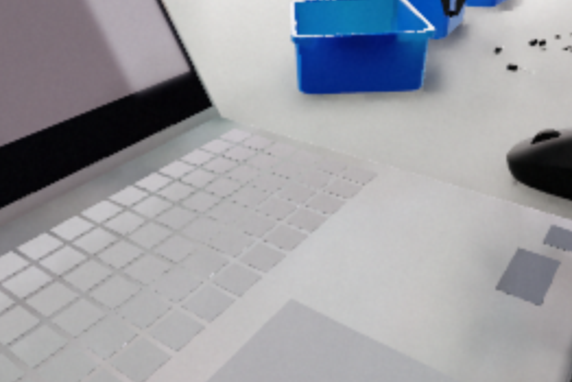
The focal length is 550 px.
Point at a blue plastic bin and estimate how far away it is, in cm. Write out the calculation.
Position in the image: (361, 60)
Endpoints: (295, 44), (427, 44)
Size in the image = 427 - 295 = 132 px
Actual size ≈ 11.2 cm
Distance from the camera = focal length * actual size / size in the image = 550 * 11.2 / 132 = 46.7 cm
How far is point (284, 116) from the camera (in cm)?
46.1
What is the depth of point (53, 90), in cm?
31.3
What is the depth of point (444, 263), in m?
0.245
